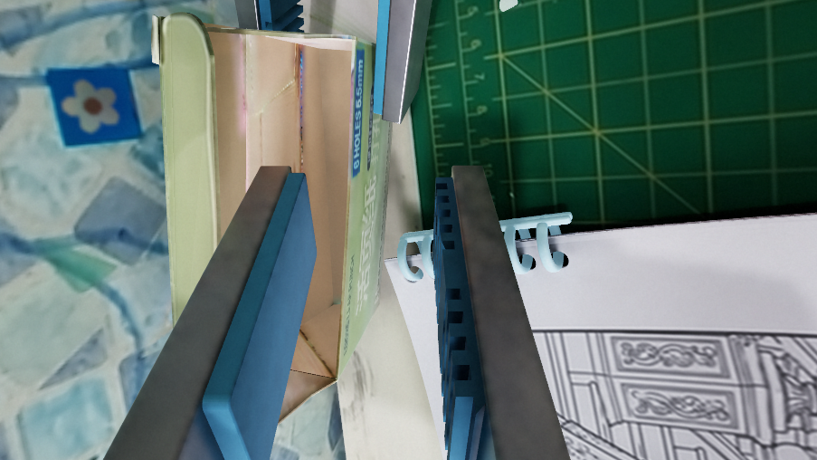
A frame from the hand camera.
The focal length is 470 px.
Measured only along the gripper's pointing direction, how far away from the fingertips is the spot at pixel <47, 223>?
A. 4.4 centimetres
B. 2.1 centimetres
B.
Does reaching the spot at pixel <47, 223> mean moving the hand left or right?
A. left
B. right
A.
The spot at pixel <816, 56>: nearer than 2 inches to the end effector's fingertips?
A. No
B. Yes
A.
